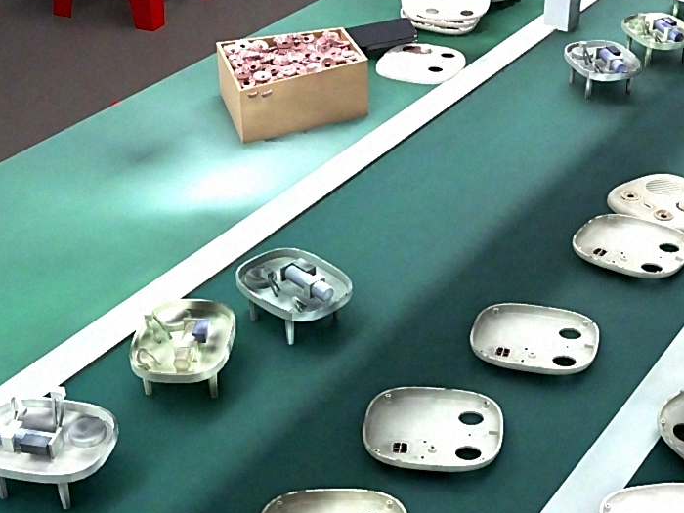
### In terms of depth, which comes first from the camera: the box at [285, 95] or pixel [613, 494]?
pixel [613, 494]

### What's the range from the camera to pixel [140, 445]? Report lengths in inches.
36.2 in

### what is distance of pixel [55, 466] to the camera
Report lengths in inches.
33.5 in

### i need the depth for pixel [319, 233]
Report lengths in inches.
46.5 in

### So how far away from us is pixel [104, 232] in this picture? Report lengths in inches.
46.5 in

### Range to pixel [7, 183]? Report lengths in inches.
49.9 in

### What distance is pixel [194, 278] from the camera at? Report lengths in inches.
43.5 in

